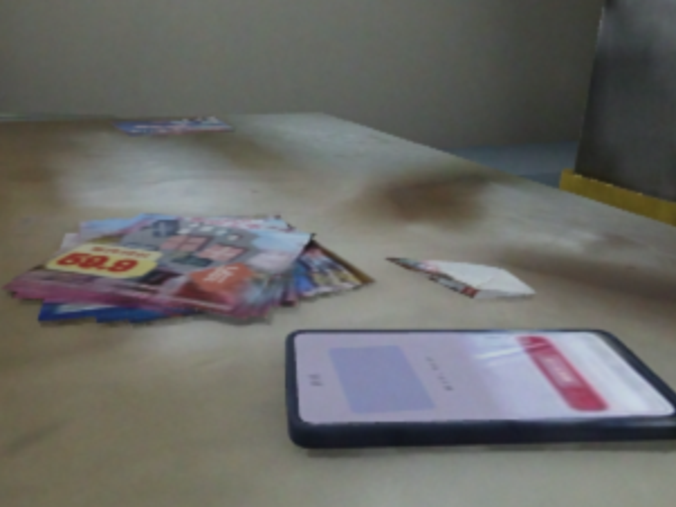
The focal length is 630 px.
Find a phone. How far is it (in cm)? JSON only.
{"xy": [483, 366], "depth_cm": 27.5}
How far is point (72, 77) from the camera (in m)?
1.827
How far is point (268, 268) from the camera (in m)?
0.379
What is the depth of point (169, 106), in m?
1.986
